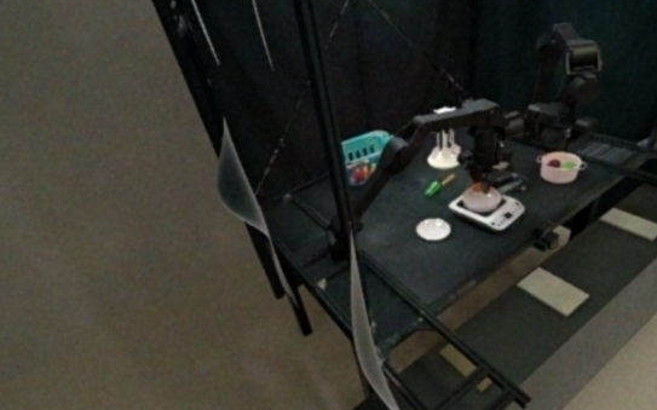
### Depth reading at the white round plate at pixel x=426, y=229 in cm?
111

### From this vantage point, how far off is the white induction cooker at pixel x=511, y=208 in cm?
107

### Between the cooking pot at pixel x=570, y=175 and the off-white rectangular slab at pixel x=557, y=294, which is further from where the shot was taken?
cooking pot

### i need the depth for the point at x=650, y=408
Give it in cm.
125

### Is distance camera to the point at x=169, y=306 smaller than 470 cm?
yes

